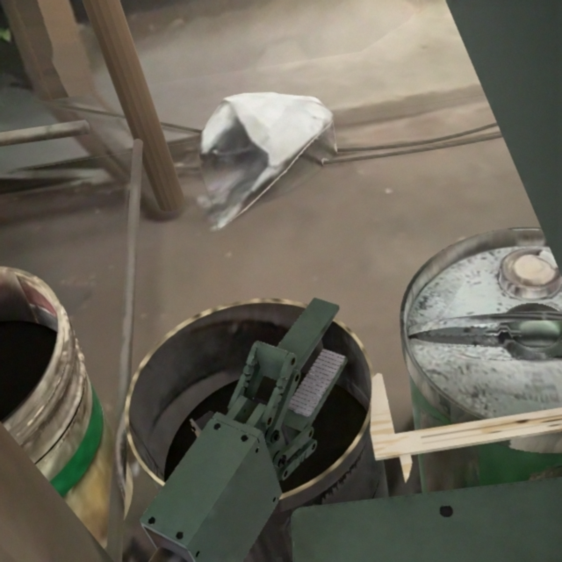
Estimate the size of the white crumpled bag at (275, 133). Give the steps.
Real span ≈ 29.5 cm
Endpoints: (202, 174), (325, 106)
Apparent span = √((325 − 202)² + (174 − 106)²) = 141 px
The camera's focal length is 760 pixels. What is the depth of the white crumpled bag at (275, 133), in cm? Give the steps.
Depth = focal length × real span / apparent span = 760 × 29.5 / 141 = 159.0 cm
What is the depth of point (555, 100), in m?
0.12
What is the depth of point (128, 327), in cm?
108.0
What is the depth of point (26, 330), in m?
1.04
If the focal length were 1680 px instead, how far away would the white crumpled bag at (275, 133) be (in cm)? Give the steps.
Depth = focal length × real span / apparent span = 1680 × 29.5 / 141 = 351.5 cm
